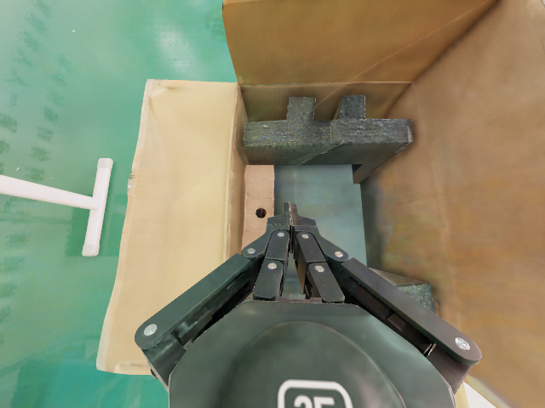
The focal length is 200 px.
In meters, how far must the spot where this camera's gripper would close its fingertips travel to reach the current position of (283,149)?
0.173

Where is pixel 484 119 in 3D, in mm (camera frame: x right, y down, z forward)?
(208, -83, 197)

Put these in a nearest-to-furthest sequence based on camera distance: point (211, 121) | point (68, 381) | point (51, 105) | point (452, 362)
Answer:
point (452, 362) → point (211, 121) → point (68, 381) → point (51, 105)

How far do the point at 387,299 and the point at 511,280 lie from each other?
190 mm

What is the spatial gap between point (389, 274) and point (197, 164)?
352 mm

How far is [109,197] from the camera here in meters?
1.021

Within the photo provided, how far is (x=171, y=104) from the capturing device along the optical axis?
29.2 cm

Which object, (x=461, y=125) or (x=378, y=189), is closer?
(x=461, y=125)

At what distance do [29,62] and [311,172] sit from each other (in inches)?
74.87

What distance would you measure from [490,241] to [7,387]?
1692 mm

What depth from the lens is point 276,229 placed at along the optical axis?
0.124m

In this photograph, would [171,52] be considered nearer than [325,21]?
No

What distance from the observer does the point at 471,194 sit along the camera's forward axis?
0.699 feet

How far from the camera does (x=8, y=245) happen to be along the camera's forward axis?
0.990 meters

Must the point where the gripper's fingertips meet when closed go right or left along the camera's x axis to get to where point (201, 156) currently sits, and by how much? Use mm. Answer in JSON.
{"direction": "left", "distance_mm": 114}

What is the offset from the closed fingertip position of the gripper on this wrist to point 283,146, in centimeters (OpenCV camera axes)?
(0.3, -9.5, 13.8)

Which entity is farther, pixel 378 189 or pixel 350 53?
pixel 378 189

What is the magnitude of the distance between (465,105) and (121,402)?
1410 millimetres

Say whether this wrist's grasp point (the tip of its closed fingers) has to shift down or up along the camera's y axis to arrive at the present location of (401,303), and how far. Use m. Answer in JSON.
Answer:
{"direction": "down", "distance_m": 0.032}

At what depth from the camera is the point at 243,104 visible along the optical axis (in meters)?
0.340

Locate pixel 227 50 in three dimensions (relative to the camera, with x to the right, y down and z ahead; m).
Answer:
(-0.260, -0.895, 1.172)

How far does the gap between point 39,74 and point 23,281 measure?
117.1 centimetres

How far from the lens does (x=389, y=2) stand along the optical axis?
7.19 inches

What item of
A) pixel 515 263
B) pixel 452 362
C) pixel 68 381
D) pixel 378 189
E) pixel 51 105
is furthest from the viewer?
pixel 51 105

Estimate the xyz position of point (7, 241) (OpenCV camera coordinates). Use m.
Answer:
(-1.310, 0.187, 0.994)

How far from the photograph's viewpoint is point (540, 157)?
153mm

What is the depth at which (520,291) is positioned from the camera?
6.61 inches
